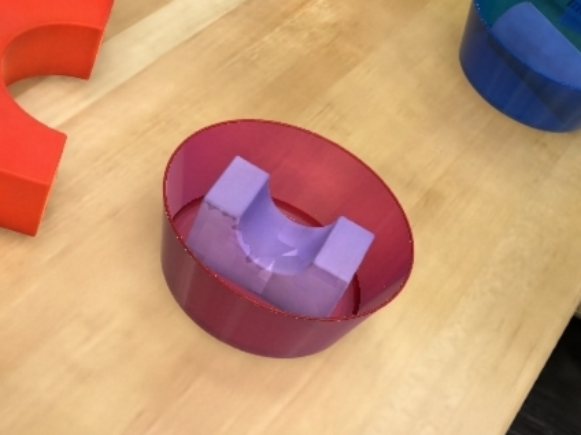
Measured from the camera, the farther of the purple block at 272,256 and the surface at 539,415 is the surface at 539,415.
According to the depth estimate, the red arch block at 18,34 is 0.54m from the camera.
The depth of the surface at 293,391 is 0.50m.
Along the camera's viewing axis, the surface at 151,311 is 0.50m out.
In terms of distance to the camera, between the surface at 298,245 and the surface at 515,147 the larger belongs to the surface at 515,147.
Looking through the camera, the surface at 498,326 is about 0.57m away.
